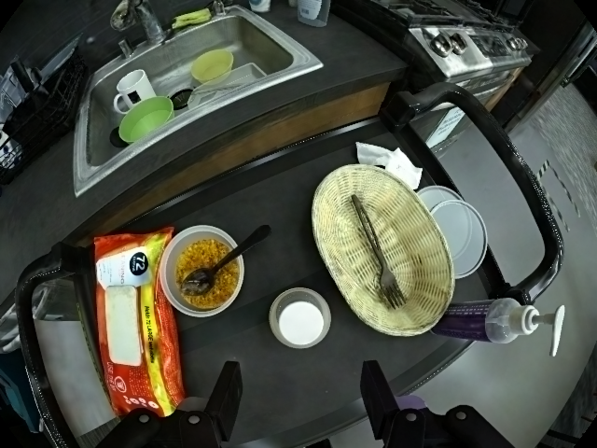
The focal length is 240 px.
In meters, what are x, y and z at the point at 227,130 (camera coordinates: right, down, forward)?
(-0.113, -0.148, 0.356)

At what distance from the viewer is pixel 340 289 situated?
0.263 meters

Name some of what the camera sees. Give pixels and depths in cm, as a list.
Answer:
- white cup (135, 90): 45.5 cm
- purple pump bottle (470, 316): 20.3 cm
- woven basket (402, 216): 32.3 cm
- orange wet wipes packet (151, 378): 22.9 cm
- service trolley (530, 290): 23.9 cm

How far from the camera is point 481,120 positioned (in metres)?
0.291

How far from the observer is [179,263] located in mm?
317

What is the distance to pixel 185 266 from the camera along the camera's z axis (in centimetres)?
31.7

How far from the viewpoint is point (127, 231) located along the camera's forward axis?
341 millimetres

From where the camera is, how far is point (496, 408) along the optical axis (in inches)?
32.92

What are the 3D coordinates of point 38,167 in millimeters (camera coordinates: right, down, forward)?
(-654, -142, 350)

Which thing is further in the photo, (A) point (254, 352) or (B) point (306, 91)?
(B) point (306, 91)

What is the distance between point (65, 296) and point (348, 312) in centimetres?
67.5

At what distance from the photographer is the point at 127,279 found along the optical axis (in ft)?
0.895

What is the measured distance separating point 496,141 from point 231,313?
0.476 metres

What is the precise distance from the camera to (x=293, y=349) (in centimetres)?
29.2

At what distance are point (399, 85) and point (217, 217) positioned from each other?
0.509 metres

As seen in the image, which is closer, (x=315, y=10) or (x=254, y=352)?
(x=254, y=352)

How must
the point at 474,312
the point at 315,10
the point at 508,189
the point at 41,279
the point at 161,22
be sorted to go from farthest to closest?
the point at 508,189 > the point at 161,22 > the point at 315,10 > the point at 41,279 > the point at 474,312

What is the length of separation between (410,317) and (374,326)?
2.63 inches
